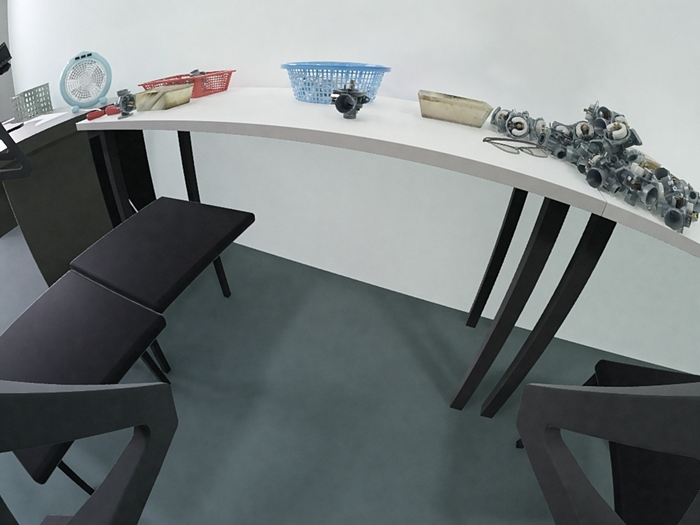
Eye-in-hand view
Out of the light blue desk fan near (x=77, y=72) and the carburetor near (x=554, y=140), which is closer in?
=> carburetor
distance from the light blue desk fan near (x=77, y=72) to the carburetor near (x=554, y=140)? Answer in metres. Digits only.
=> 1.779
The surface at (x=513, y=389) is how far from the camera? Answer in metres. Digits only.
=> 0.754
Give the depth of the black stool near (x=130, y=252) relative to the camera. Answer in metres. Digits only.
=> 0.745
